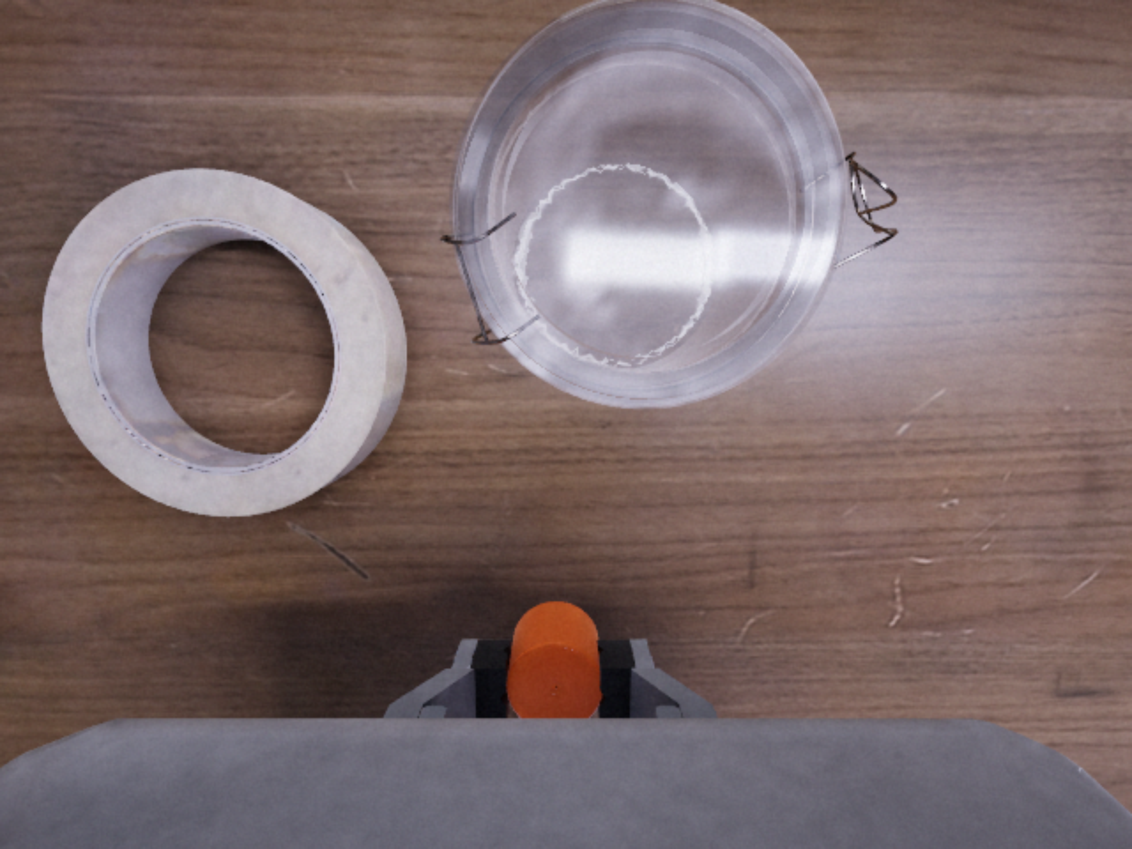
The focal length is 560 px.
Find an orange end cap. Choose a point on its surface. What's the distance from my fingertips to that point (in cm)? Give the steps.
Where the fingertips would meet: pixel (554, 658), depth ≈ 16.7 cm
Orange end cap: pixel (547, 681), depth ≈ 15.0 cm
Forward = object depth - fingertip depth = 15.0 - 16.7 = -1.7 cm
Right of the fingertips ≈ -0.1 cm
Down from the fingertips ≈ -0.1 cm
Distance = √(forward² + right² + down²) = √((-1.7)² + (-0.1)² + (-0.1)²) = 1.7 cm
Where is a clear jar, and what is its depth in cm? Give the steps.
Position in the image: (711, 229)
Opposite edges: (502, 346), (795, 53)
Size in pixels = √((795 - 502)² + (346 - 53)²) = 414 px
Physical size ≈ 8.0 cm
Depth = focal length × physical size / size in pixels = 560 × 8.0 / 414 = 10.8 cm
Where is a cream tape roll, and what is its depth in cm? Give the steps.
Position in the image: (117, 365)
Opposite edges: (55, 263), (387, 429)
Size in pixels = √((387 - 55)² + (429 - 263)²) = 371 px
Physical size ≈ 11.7 cm
Depth = focal length × physical size / size in pixels = 560 × 11.7 / 371 = 17.7 cm
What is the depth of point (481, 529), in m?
0.216
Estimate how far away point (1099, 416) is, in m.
0.208
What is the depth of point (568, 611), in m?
0.167
